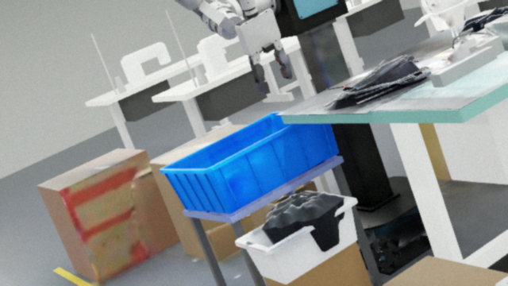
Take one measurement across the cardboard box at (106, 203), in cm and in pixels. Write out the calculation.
Actual span ≈ 73.0 cm
Opposite edges: (88, 162), (135, 265)
Span in the image = √((135 - 88)² + (265 - 162)²) = 113 px
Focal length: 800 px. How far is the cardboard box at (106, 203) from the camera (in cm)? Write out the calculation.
Depth = focal length · actual span / span in the image = 800 · 73.0 / 113 = 516.8 cm
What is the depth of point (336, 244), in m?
2.660
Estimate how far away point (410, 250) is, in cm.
355.8
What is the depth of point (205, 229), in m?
4.382
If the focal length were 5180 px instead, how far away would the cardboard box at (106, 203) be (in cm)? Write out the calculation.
Depth = focal length · actual span / span in the image = 5180 · 73.0 / 113 = 3346.4 cm
